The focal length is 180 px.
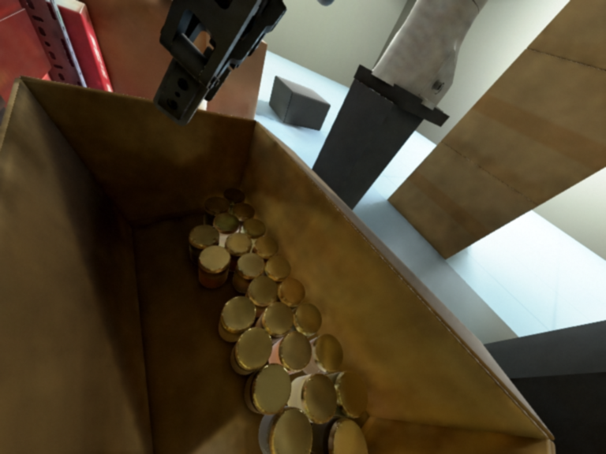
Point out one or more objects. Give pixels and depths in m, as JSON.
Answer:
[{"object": "flat red carton", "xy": [91, 76], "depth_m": 0.446}, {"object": "dark crate", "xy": [286, 96], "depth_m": 1.055}]

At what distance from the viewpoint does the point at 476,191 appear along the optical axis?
2.200 ft

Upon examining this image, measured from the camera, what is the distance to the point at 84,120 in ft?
0.73

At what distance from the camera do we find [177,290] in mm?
327

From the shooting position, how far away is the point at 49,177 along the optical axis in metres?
0.17

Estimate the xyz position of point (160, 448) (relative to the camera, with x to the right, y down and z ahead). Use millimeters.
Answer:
(-169, 263, 216)

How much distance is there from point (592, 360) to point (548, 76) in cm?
73.7

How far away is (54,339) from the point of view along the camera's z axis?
11.9 cm

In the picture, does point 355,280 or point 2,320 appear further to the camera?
point 355,280

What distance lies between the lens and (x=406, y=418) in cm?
25.0

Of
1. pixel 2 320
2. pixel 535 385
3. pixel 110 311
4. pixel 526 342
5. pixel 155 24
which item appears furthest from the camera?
pixel 155 24

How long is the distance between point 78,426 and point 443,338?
29.4cm

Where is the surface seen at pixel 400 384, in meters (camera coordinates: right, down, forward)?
(0.129, 0.209, 0.242)

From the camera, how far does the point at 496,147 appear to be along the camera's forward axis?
0.62 metres

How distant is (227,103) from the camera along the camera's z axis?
80.6cm

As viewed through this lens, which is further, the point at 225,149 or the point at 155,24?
the point at 155,24

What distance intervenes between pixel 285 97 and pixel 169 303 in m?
1.17

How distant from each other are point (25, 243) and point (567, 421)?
603 millimetres
